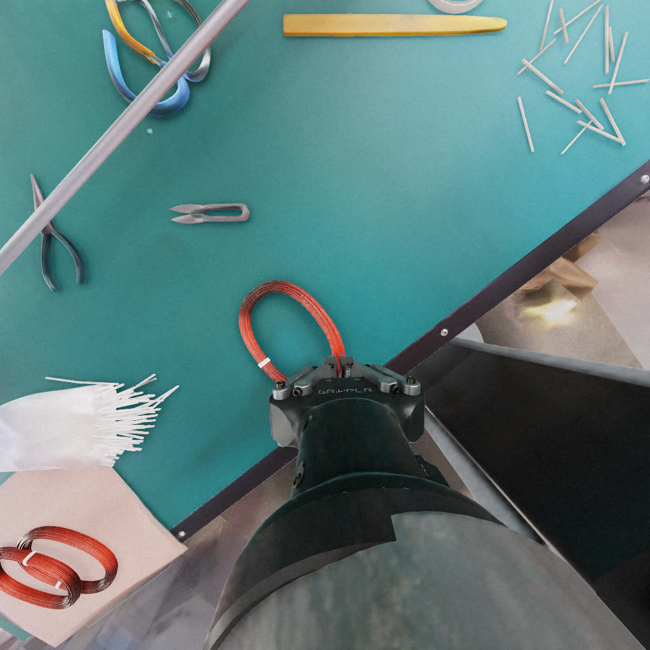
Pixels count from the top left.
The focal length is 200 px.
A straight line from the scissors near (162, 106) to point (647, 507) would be 51.5cm long.
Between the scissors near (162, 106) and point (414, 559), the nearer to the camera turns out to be point (414, 559).
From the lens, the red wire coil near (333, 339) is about 22.5cm away.
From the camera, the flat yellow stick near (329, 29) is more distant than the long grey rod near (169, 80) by 3.1cm.
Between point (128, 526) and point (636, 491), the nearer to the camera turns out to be point (636, 491).
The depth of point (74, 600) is 29.8cm.
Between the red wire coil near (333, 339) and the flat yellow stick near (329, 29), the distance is 32.3cm.
